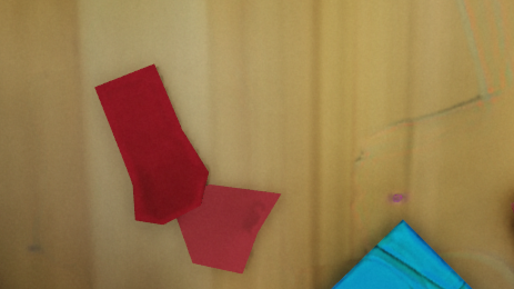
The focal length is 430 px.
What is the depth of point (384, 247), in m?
0.187
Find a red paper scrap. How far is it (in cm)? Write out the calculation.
Pixel: (221, 216)
Endpoints: (215, 267), (232, 188)
Apparent size = √((232 - 215)² + (267 - 188)²) = 81 px
True size ≈ 3.6 cm
Depth = focal length × true size / apparent size = 430 × 3.6 / 81 = 19.1 cm
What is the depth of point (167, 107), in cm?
18.2
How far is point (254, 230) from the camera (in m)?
0.188
